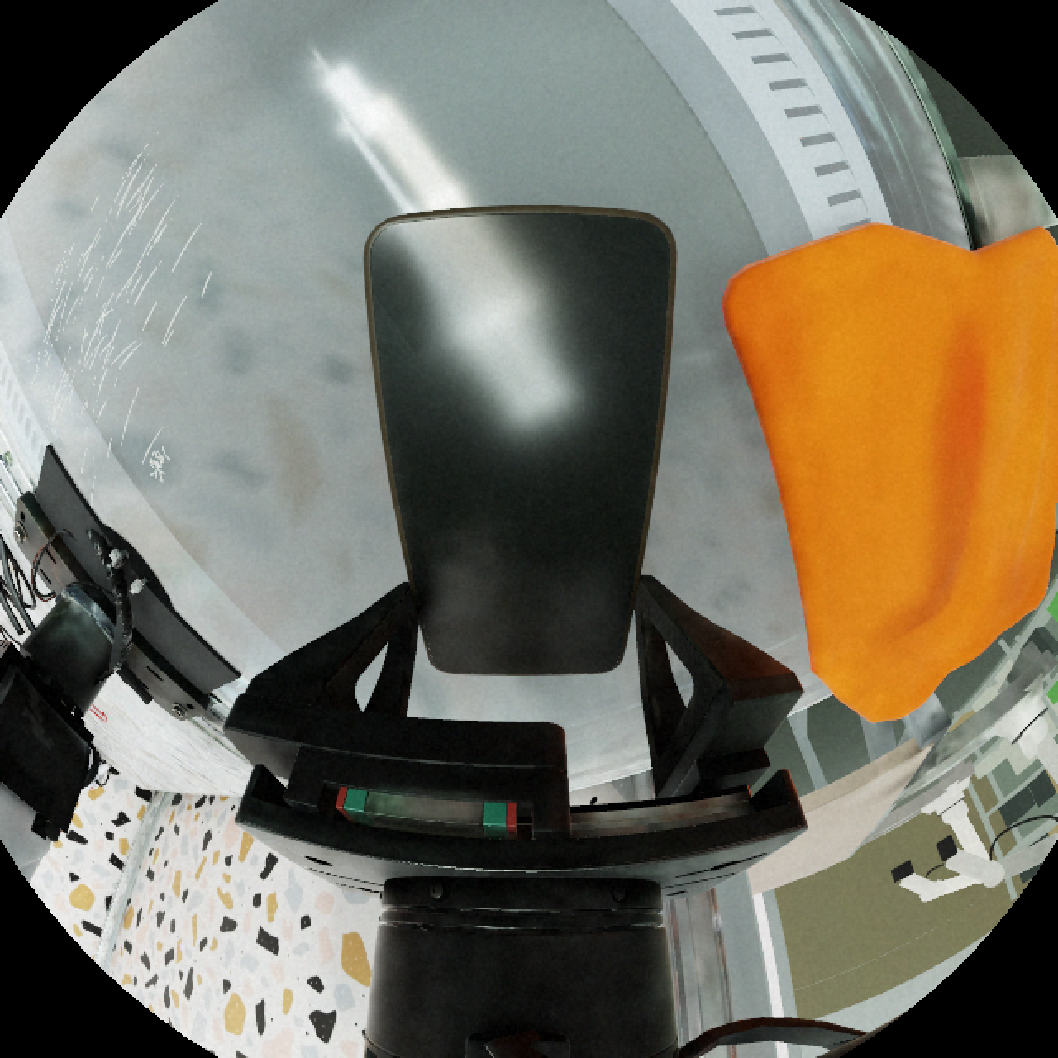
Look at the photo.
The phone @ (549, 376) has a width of 7.5 centimetres.
